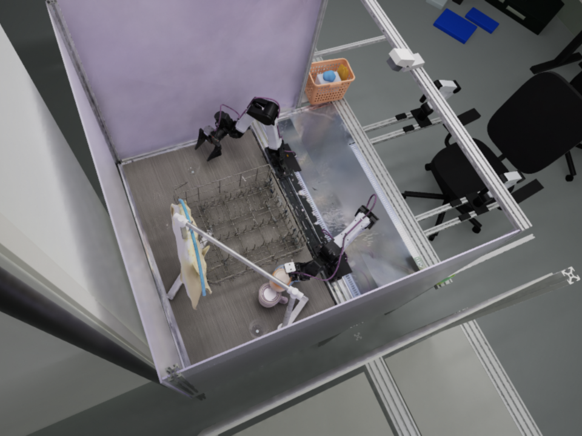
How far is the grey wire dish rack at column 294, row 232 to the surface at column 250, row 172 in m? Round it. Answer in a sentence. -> The estimated distance from the surface at column 250, row 172 to the grey wire dish rack at column 294, row 232 is 0.4 m.
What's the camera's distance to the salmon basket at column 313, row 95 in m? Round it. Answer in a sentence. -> The z-distance from the camera to the salmon basket at column 313, row 95 is 2.4 m.
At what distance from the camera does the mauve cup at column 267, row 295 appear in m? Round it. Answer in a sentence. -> The mauve cup at column 267, row 295 lies at roughly 1.9 m from the camera.
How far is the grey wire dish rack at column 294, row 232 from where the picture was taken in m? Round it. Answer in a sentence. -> From where the picture was taken, the grey wire dish rack at column 294, row 232 is about 2.1 m away.
